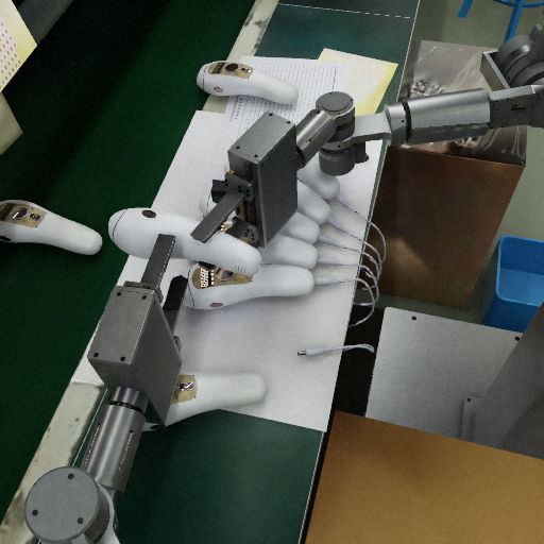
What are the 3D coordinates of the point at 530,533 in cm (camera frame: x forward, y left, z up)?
(66.2, -29.0, -29.3)

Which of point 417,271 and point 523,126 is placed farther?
point 417,271

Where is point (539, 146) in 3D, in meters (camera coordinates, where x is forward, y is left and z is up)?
(2.039, -0.922, 0.434)

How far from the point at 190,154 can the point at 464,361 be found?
64.8cm

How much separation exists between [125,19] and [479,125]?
83.6cm

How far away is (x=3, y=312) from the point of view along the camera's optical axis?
882mm

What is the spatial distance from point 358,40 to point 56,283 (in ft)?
2.525

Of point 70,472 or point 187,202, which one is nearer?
point 70,472

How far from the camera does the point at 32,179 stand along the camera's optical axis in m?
1.037

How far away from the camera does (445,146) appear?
1.246m

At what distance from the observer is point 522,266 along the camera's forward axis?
1.728 metres

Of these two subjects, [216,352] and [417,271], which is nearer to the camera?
[216,352]

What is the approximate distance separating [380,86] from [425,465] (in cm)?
71.6

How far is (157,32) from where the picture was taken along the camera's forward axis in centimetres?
126.6

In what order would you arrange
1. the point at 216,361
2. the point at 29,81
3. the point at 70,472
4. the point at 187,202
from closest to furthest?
the point at 70,472 < the point at 216,361 < the point at 187,202 < the point at 29,81

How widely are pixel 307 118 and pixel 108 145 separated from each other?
0.434m

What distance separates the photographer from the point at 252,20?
1.270m

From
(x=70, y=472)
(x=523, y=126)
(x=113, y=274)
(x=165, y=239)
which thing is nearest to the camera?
(x=70, y=472)

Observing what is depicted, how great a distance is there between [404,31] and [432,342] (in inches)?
25.25

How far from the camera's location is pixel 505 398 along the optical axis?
0.853 m

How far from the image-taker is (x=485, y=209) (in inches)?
52.98

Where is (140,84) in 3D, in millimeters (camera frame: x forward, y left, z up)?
(1170, 260, 371)

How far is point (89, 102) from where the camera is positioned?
1146mm
